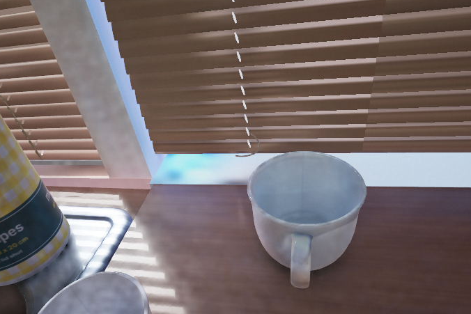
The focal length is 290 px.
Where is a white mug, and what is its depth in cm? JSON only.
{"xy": [281, 193], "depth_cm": 33.3}
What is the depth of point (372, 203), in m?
0.35
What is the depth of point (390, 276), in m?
0.27
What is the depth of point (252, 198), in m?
0.26
